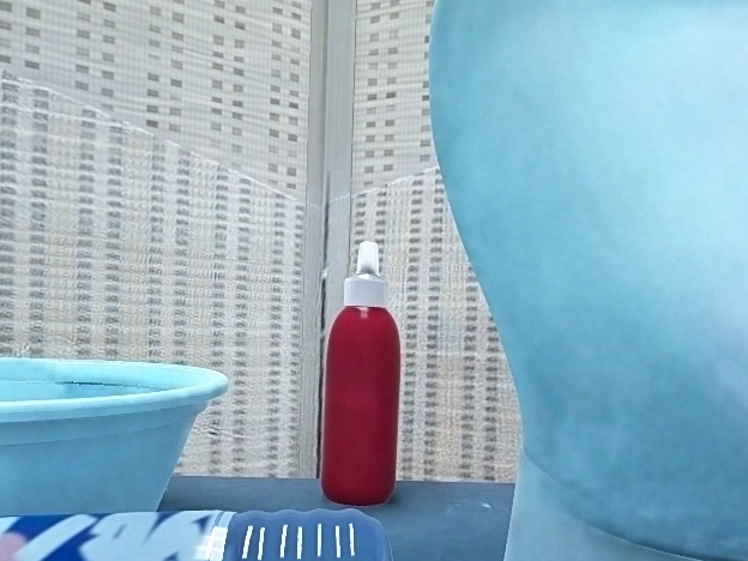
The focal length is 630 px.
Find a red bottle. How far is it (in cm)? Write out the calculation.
Location: (347, 445)
Endpoints: (356, 505), (366, 307)
Apparent size = √((366 - 356)² + (505 - 307)²) = 198 px
Physical size ≈ 13.6 cm
Distance from the camera = focal length · physical size / apparent size = 630 · 13.6 / 198 = 43.3 cm
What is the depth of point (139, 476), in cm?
26.2
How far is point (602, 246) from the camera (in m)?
0.10
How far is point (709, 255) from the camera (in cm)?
8.6
